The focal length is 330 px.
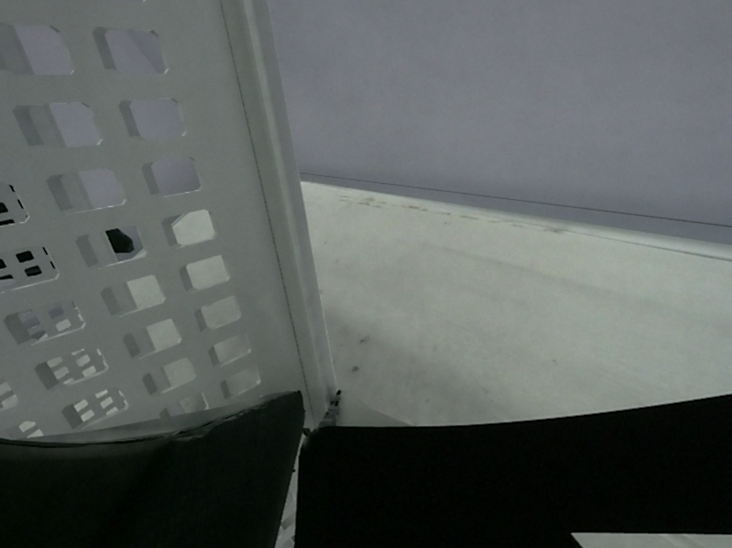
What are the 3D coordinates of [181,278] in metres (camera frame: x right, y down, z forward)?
(-0.040, 0.001, 0.072)

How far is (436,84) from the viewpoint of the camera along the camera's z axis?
0.301 meters

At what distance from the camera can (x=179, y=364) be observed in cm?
38.9

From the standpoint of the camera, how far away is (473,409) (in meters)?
0.235

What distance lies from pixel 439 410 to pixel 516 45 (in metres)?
0.270

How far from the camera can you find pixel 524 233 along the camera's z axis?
315 mm

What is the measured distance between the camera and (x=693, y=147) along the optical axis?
8.79 inches

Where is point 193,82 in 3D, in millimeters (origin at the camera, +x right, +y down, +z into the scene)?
(-33, -37, 64)

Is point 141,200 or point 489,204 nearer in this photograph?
point 141,200

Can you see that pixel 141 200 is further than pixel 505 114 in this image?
No

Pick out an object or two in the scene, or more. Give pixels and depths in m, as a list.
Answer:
- white plastic basket (280, 336): 0.092 m

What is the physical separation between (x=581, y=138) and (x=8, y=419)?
13.23 inches

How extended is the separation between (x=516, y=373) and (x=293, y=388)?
19.3cm

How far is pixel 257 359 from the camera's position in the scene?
89mm

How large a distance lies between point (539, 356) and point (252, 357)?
220mm

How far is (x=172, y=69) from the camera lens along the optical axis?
61 millimetres

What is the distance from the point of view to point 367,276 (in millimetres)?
360

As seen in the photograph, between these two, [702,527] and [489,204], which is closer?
[702,527]
